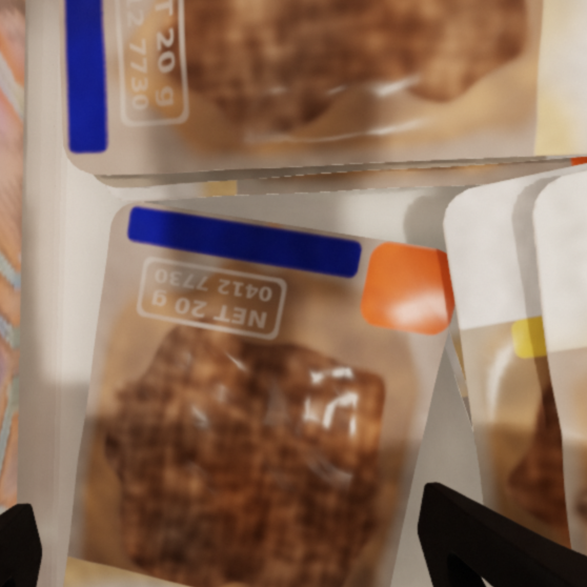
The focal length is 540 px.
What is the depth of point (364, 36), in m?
0.097
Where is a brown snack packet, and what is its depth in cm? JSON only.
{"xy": [196, 436], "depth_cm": 12.7}
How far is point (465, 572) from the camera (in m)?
0.105
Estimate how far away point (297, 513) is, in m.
0.127
